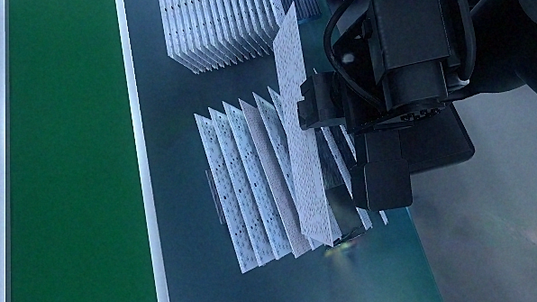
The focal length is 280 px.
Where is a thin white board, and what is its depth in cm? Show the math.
Position in the image: (311, 172)
Edges: (282, 22), (317, 240)
Apparent size = √((317 - 282)² + (240 - 22)²) = 221 px
Real size ≈ 37.3 cm
Distance from the camera = focal length × real size / apparent size = 280 × 37.3 / 221 = 47.3 cm
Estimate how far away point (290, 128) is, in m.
0.518
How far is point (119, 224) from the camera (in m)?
0.786
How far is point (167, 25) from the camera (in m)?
0.770
